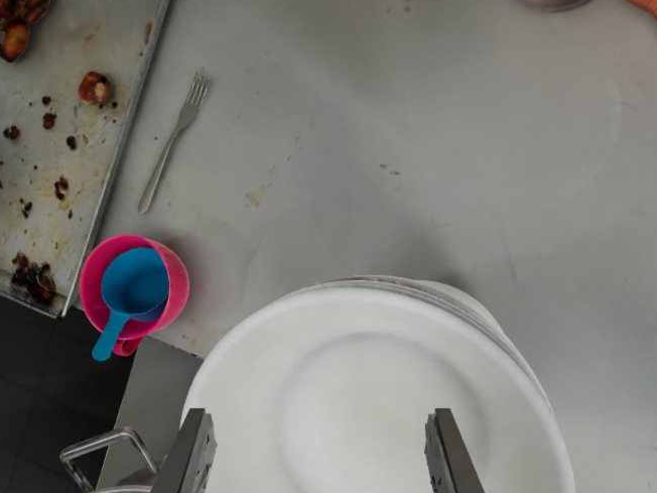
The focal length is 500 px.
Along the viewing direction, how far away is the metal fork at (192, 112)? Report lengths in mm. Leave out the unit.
648
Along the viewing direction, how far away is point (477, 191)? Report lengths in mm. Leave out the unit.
563
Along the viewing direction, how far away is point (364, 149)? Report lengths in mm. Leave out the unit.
596
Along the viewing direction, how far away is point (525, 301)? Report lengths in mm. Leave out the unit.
543
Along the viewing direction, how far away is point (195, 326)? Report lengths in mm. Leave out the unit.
632
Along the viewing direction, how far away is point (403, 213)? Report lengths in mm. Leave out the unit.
580
